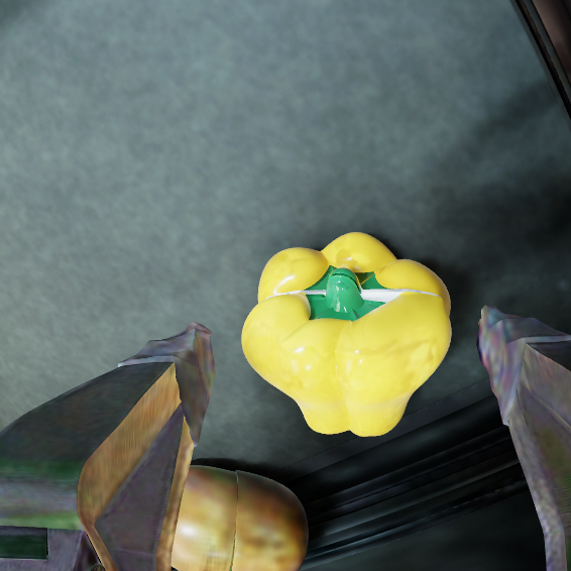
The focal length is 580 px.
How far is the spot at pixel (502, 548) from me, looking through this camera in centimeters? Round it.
25 cm.

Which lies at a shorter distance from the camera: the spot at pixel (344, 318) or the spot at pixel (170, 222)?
The spot at pixel (344, 318).

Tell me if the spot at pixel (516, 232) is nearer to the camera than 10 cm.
No.

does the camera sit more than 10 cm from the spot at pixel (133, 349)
Yes.

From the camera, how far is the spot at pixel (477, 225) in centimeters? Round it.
16 cm.

